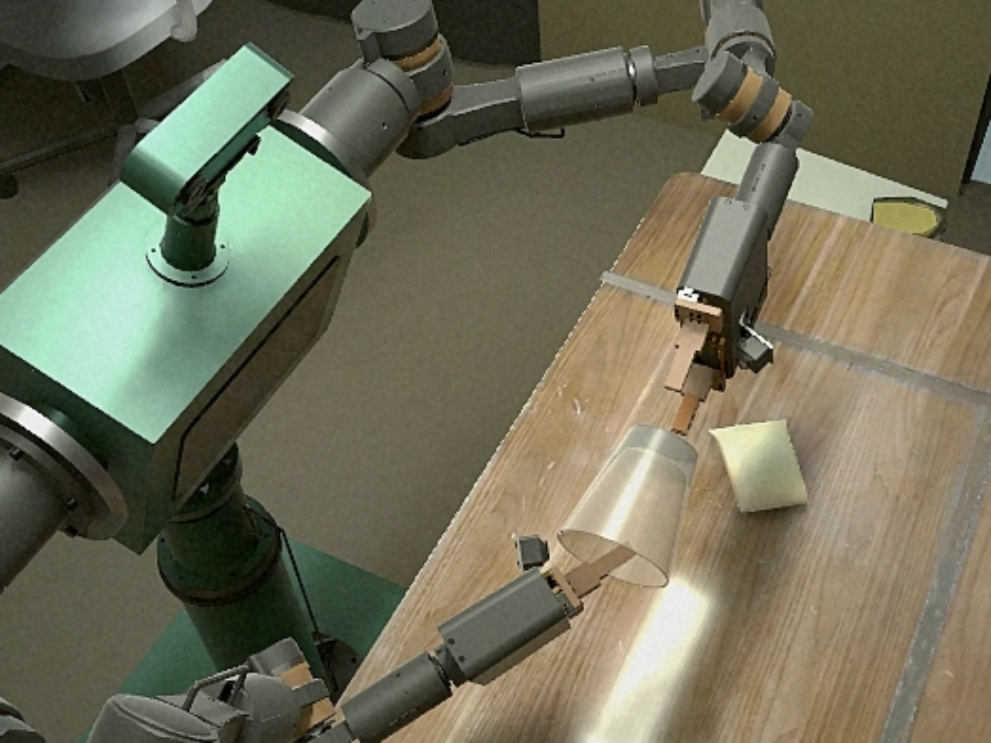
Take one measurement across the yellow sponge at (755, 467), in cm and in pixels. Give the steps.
True span ≈ 7.3 cm
Opposite edges: (729, 475), (795, 455)
Span in pixels = √((795 - 729)² + (475 - 455)²) = 69 px
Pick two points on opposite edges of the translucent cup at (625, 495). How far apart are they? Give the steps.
True span ≈ 7.5 cm
Opposite edges: (595, 479), (681, 525)
Span in pixels = √((681 - 595)² + (525 - 479)²) = 98 px
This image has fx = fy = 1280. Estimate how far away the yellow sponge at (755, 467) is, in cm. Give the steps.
Depth = focal length × true span / span in pixels = 1280 × 7.3 / 69 = 135.4 cm
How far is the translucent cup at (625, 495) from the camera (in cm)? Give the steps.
Depth = focal length × true span / span in pixels = 1280 × 7.5 / 98 = 98.0 cm
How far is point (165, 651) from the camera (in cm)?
191.8
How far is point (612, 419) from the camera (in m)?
1.364
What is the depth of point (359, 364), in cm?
259.3
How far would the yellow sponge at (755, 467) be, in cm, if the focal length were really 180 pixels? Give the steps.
Depth = focal length × true span / span in pixels = 180 × 7.3 / 69 = 19.0 cm
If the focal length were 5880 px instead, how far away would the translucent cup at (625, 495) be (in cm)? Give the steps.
Depth = focal length × true span / span in pixels = 5880 × 7.5 / 98 = 450.0 cm
